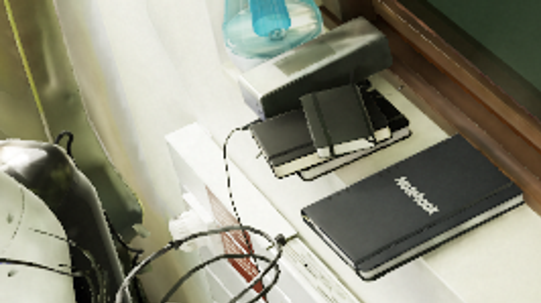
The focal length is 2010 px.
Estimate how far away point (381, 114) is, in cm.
230.9
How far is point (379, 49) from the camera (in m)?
2.387
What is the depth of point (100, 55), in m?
3.058
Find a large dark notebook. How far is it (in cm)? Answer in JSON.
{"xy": [409, 218], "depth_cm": 219.1}
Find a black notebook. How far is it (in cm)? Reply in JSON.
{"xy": [330, 135], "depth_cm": 226.4}
